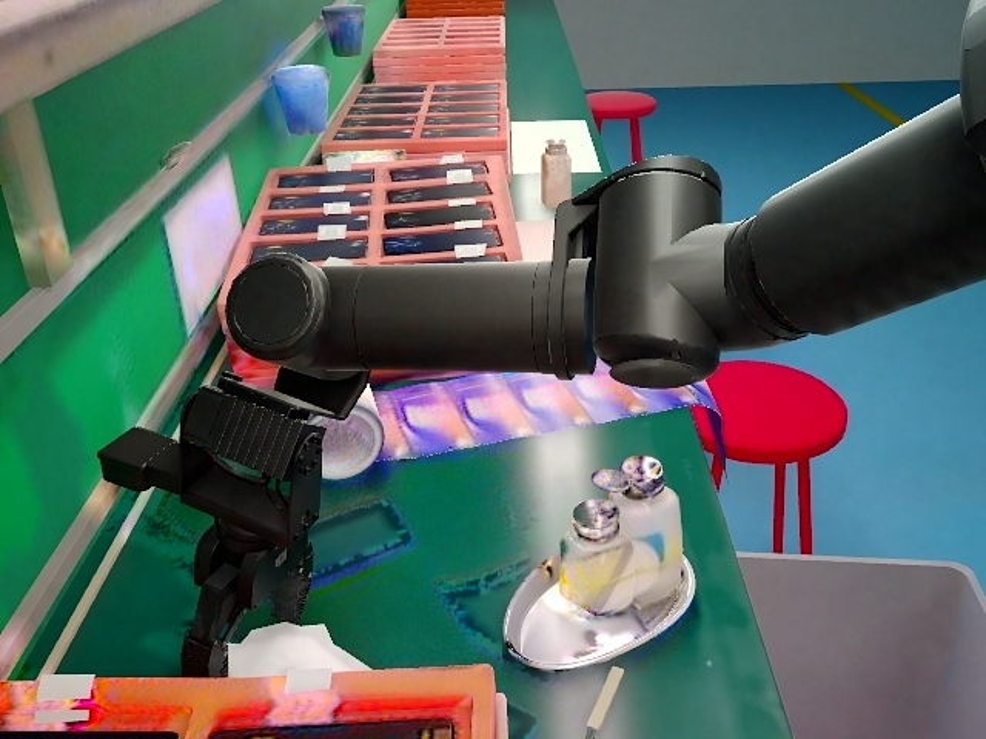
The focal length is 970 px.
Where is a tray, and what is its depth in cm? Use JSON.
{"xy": [413, 145], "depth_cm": 193.1}
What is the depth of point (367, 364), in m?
0.66
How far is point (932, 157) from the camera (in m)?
0.43
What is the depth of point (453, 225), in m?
1.42
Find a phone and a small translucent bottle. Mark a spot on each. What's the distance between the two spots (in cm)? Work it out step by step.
Phone: at (461, 237), depth ≈ 137.4 cm
Small translucent bottle: at (598, 578), depth ≈ 82.0 cm
Offset across the image ≈ 38.8 cm
Depth offset = 137.4 − 82.0 = 55.4 cm
Straight-line distance = √(offset across the image² + depth offset²) = √(38.8² + 55.4²) = 67.6 cm
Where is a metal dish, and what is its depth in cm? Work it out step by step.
Position in the image: (552, 639)
Edges: (507, 610), (682, 614)
Apparent size = √((682 − 507)² + (614 − 610)²) = 175 px
Real size ≈ 15.0 cm
Depth = focal length × real size / apparent size = 970 × 15.0 / 175 = 83.1 cm
